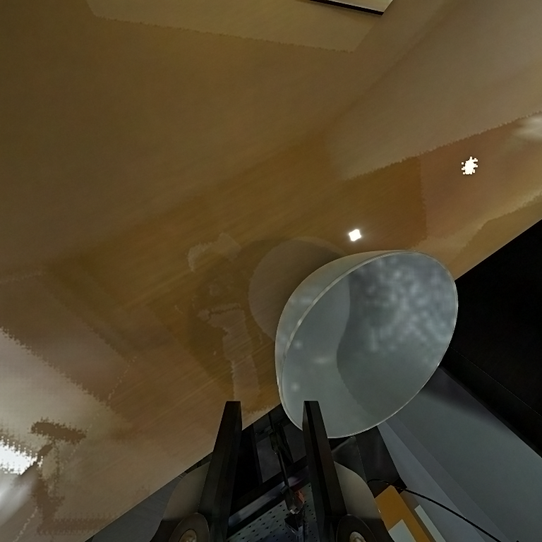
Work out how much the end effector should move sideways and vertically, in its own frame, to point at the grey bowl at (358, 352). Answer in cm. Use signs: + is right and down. [11.1, 5.4]
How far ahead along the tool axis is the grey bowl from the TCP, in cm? 10.8
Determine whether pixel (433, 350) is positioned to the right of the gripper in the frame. Yes.
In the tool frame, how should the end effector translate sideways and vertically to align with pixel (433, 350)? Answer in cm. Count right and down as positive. [16.7, 2.1]
